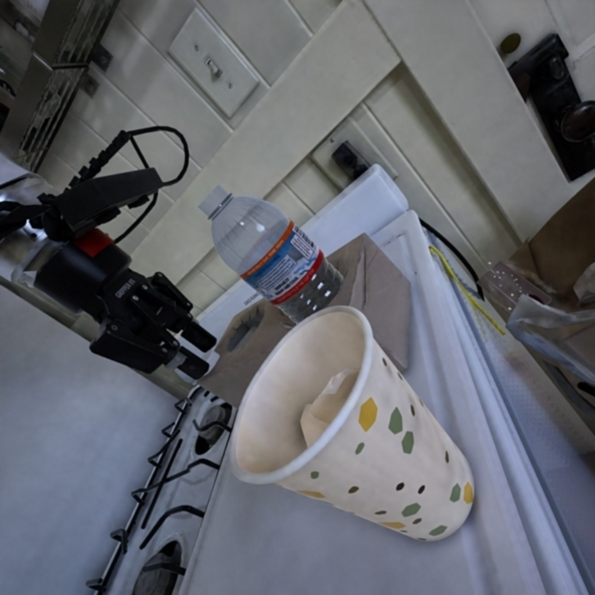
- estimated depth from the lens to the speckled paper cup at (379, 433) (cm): 13
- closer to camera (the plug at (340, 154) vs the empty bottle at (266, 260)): empty bottle
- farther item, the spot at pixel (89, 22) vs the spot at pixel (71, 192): spot at pixel (89, 22)
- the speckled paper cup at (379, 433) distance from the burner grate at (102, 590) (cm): 58
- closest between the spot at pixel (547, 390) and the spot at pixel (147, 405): spot at pixel (547, 390)
